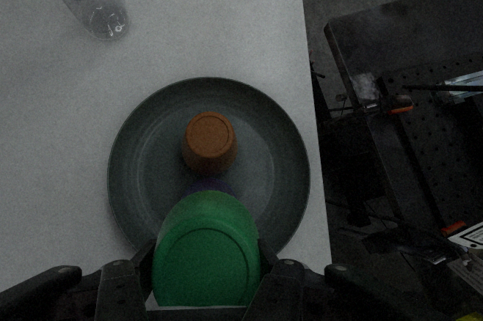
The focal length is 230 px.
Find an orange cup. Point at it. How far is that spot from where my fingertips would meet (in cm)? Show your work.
Where the fingertips would meet: pixel (207, 254), depth ≈ 14.3 cm
Orange cup: pixel (211, 130), depth ≈ 24.3 cm
Ahead = object depth − fingertip depth = 24.3 − 14.3 = 10.0 cm
Right of the fingertips ≈ 0.0 cm
Down from the fingertips ≈ -8.3 cm
Straight-line distance = √(ahead² + right² + down²) = √(10.0² + 0.0² + (-8.3)²) = 13.0 cm
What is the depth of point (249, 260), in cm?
10.7
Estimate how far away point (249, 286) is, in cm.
10.5
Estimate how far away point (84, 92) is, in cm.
33.6
